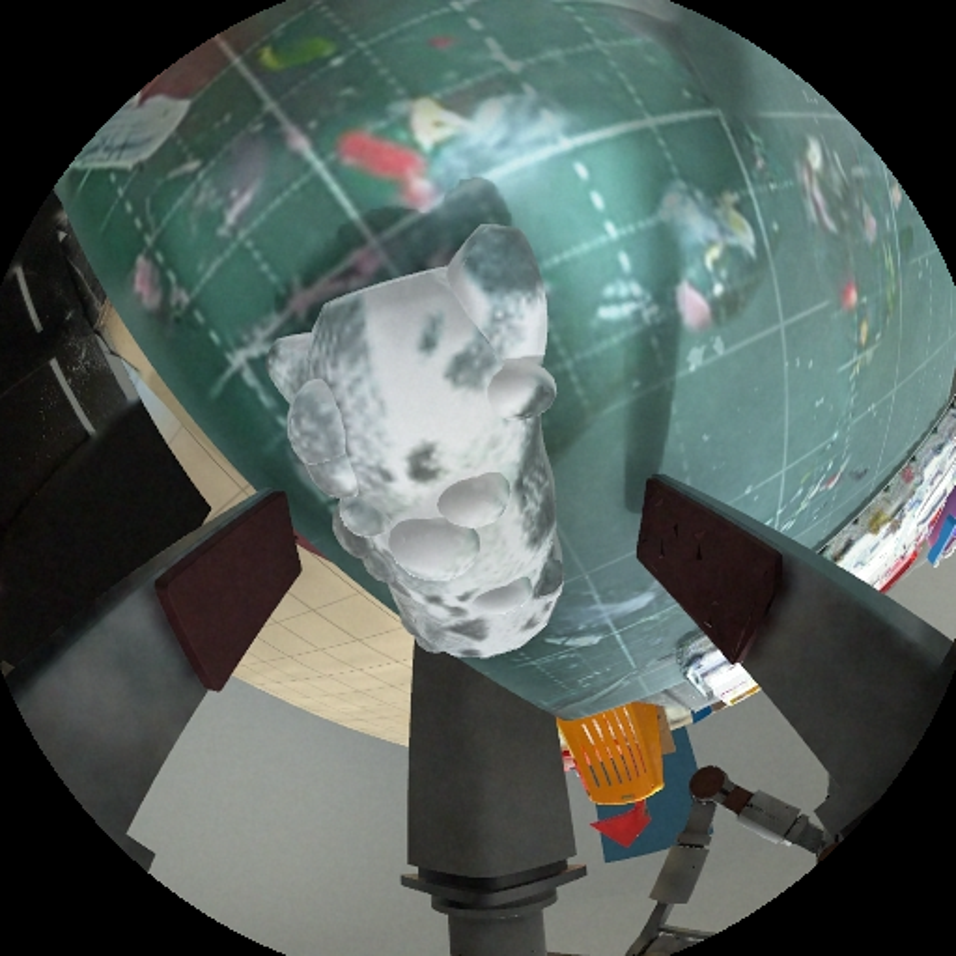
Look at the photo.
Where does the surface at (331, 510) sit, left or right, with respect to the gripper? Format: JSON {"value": "left"}
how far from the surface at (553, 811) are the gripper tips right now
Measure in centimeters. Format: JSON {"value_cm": 39.4}
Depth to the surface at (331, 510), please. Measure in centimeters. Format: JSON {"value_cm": 8.3}
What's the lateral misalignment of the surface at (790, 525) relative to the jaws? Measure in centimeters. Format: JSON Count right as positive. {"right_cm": 12.6}
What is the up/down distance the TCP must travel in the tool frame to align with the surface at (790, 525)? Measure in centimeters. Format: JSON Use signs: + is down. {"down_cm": 1.3}
